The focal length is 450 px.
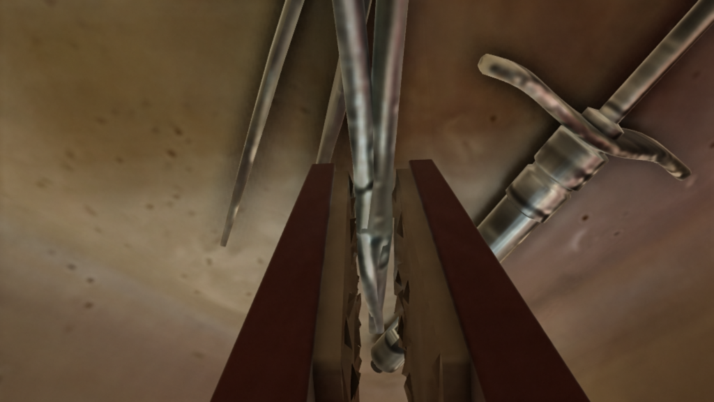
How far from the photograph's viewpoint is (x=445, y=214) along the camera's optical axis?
0.162 ft

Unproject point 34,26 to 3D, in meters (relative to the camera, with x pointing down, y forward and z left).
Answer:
(-0.032, 0.081, 0.058)

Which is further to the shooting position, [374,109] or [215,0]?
[215,0]

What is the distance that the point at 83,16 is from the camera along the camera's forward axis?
0.081m

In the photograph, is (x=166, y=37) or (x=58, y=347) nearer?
(x=166, y=37)

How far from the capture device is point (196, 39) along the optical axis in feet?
0.280

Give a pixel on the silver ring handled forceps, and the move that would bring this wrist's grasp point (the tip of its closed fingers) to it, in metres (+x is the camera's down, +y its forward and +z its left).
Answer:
(375, 223), offset (-0.002, -0.004, 0.000)

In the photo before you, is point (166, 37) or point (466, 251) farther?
point (166, 37)

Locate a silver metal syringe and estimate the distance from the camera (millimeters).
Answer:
(583, 144), 95 millimeters

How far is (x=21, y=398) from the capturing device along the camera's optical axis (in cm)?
10.6

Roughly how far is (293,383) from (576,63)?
9.4cm

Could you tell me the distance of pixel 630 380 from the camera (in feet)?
0.440

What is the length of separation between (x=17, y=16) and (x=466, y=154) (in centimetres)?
9.3

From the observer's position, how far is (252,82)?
0.091 meters

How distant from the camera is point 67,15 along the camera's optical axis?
81mm

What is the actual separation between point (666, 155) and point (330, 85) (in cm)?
7.4

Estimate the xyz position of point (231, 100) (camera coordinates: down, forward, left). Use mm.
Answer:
(-21, 93, 26)

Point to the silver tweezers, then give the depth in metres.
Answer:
(271, 70), 0.079 metres

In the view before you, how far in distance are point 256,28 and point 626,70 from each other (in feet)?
0.259

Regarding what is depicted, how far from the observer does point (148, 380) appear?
0.127 meters
